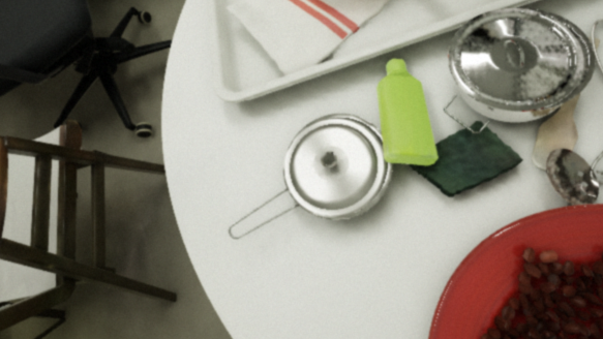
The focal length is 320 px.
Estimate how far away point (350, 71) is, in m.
0.360
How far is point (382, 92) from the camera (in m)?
0.304
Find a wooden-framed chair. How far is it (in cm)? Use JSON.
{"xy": [18, 217], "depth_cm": 92.8}
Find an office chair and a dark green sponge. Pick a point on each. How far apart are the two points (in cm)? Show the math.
Office chair: at (13, 18), depth ≈ 113.7 cm
Dark green sponge: at (491, 155), depth ≈ 26.9 cm
Difference across the image ≈ 123.4 cm
Depth difference = 113.7 - 26.9 = 86.8 cm
Total distance = √(difference across the image² + depth difference²) = √(123.4² + 86.8²) = 150.9 cm
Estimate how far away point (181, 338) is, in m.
1.032
